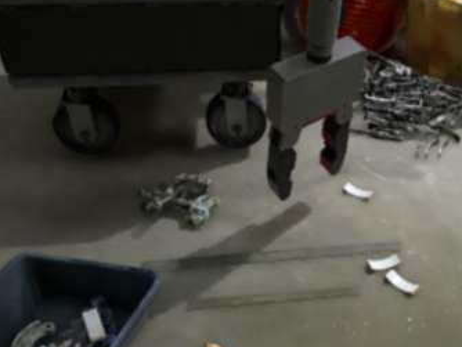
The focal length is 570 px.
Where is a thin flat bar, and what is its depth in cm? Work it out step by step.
Pixel: (334, 292)
Endpoints: (188, 305), (359, 289)
Apparent span = sqrt((359 - 188)^2 + (305 - 289)^2) = 172 px
Physical span ≈ 30.7 cm
Distance from the camera = focal length * physical span / apparent span = 570 * 30.7 / 172 = 101.7 cm
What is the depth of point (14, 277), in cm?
93.8
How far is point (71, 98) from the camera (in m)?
1.19
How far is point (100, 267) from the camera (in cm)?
93.6
